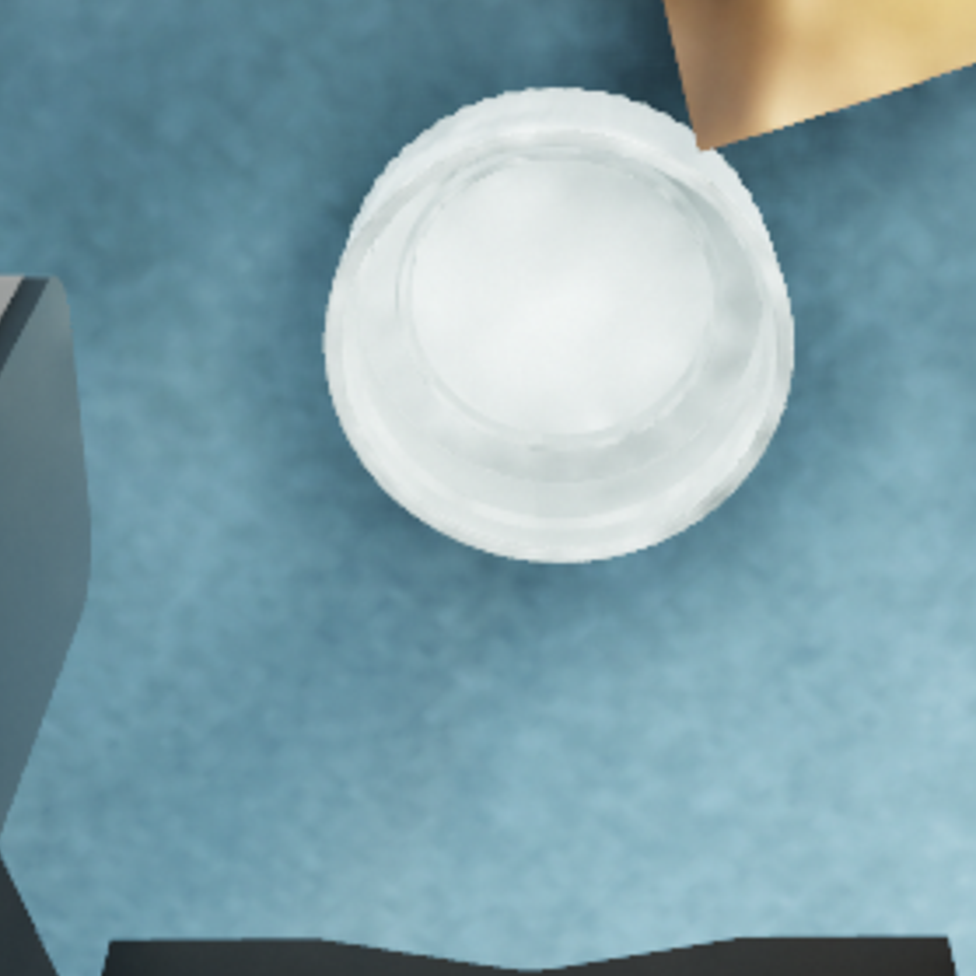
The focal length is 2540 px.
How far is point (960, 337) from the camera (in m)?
0.19
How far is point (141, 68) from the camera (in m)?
0.18
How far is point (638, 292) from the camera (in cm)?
18.8
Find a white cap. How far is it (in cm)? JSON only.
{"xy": [533, 327], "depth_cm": 19.0}
